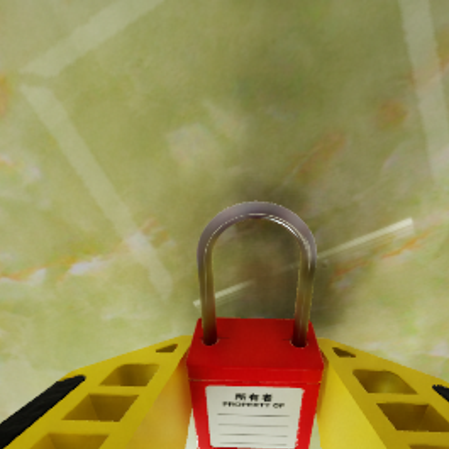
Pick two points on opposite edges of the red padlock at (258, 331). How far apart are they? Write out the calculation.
Real size ≈ 3.7 cm
Edges: (195, 331), (314, 331)
Size in the image = 314 - 195 = 119 px
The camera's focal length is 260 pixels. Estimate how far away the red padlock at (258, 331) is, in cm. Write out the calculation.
Depth = focal length * real size / size in the image = 260 * 3.7 / 119 = 8.1 cm
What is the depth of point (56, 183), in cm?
8.3
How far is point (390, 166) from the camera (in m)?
0.075
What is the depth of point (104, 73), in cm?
7.0
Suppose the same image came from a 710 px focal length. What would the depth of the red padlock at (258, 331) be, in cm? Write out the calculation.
Depth = focal length * real size / size in the image = 710 * 3.7 / 119 = 22.1 cm
